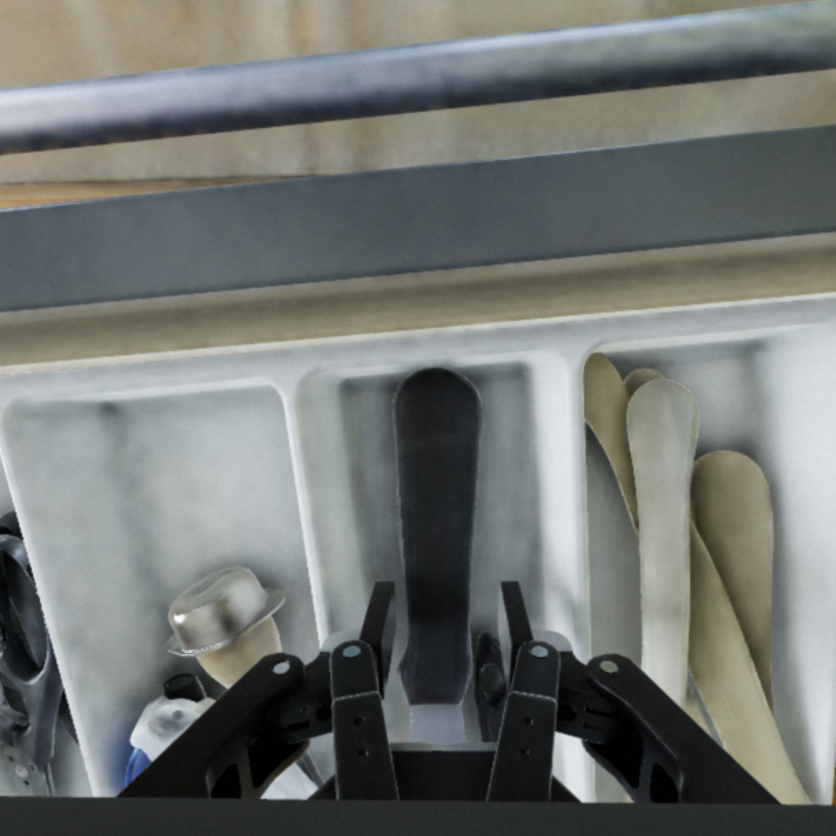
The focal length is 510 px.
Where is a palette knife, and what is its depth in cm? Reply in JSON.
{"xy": [438, 445], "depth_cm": 19.4}
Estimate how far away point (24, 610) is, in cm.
21.4
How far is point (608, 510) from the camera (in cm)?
22.2
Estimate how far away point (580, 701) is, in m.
0.14
